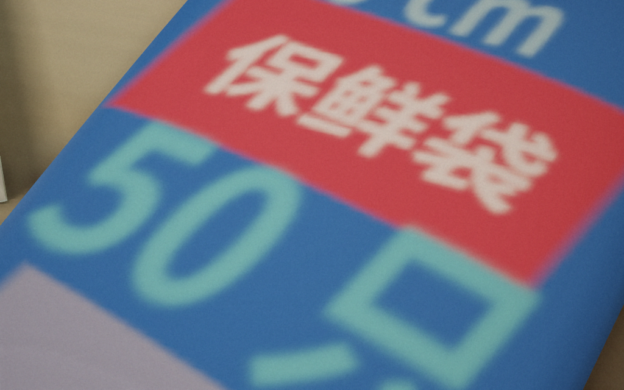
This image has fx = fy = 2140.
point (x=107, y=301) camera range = 508 millimetres.
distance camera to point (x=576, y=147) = 514 millimetres.
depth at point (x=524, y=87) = 528 millimetres.
